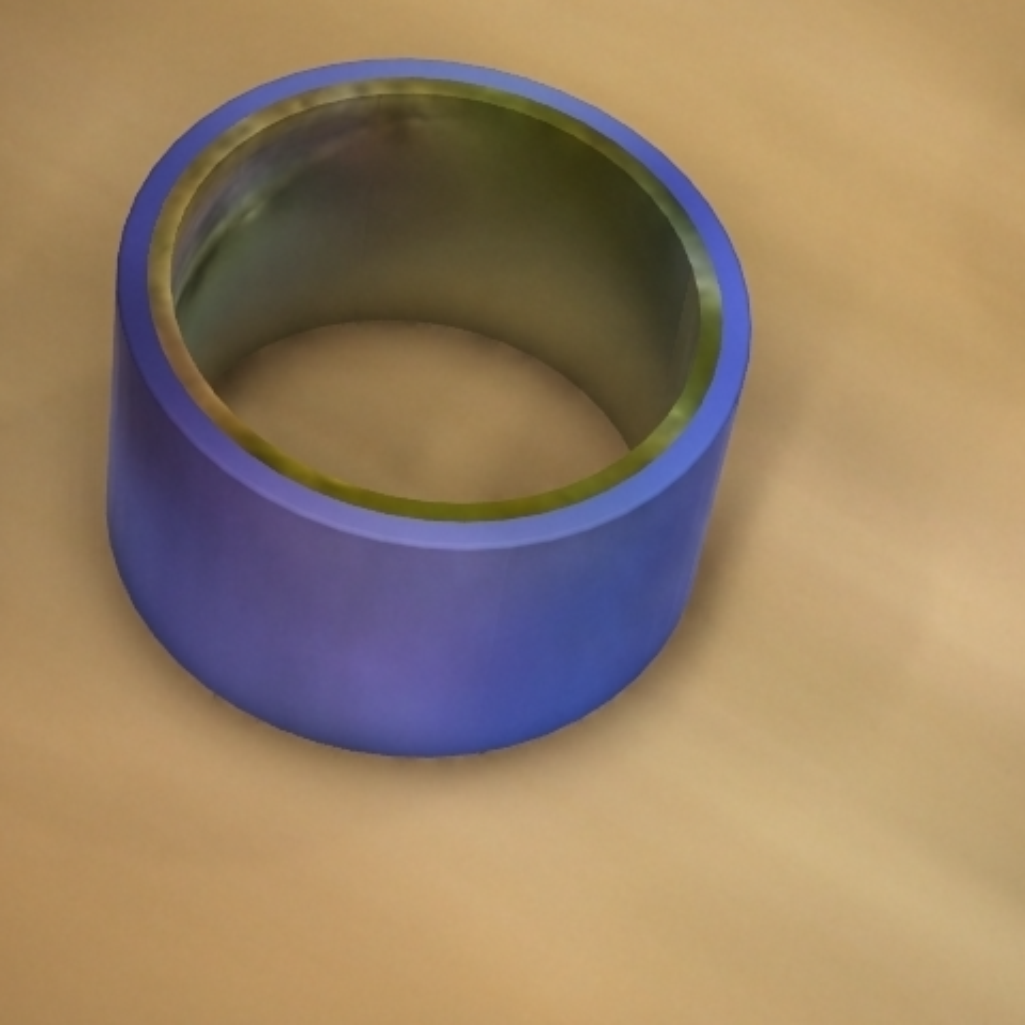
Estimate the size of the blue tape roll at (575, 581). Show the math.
Actual size ≈ 9.6 cm
Edge pixels: (407, 755), (447, 61)
Apparent size = √((447 − 407)² + (755 − 61)²) = 695 px
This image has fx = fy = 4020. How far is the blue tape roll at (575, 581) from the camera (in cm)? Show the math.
Distance from the camera = focal length × actual size / apparent size = 4020 × 9.6 / 695 = 55.5 cm
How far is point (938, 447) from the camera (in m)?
0.59
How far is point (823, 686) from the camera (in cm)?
56.6
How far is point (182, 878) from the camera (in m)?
0.53
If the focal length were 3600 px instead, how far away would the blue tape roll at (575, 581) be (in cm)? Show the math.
Distance from the camera = focal length × actual size / apparent size = 3600 × 9.6 / 695 = 49.7 cm
